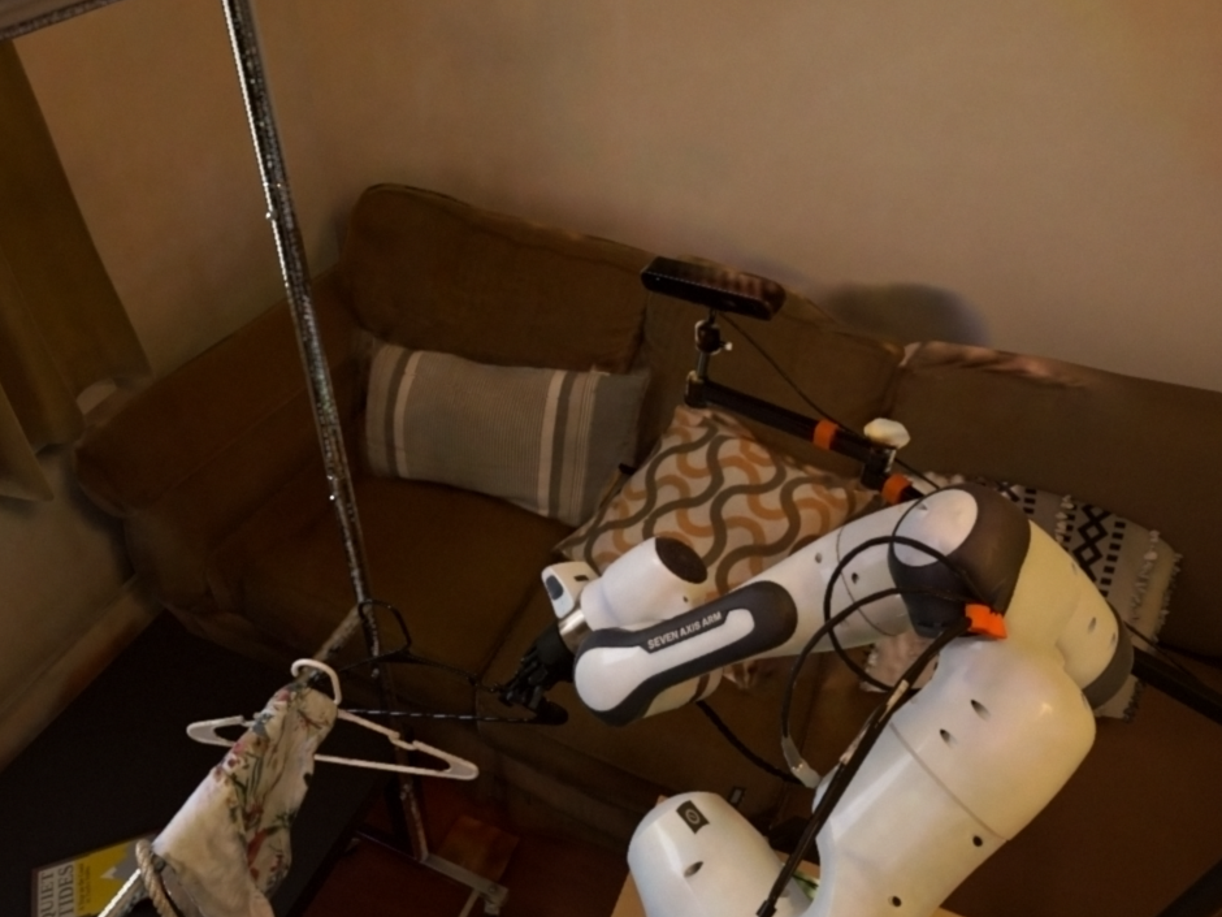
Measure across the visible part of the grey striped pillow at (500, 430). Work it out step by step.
Actual size ≈ 27.5 cm
Opposite edges: (490, 495), (510, 366)
Size in pixels = √((510 − 490)² + (495 − 366)²) = 131 px
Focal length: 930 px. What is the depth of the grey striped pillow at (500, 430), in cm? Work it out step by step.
Depth = focal length × actual size / size in pixels = 930 × 27.5 / 131 = 195.2 cm
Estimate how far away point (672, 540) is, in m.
1.016
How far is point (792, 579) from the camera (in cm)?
83.8
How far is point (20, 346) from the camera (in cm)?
151.6
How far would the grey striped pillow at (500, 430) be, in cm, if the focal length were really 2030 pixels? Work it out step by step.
Depth = focal length × actual size / size in pixels = 2030 × 27.5 / 131 = 426.1 cm
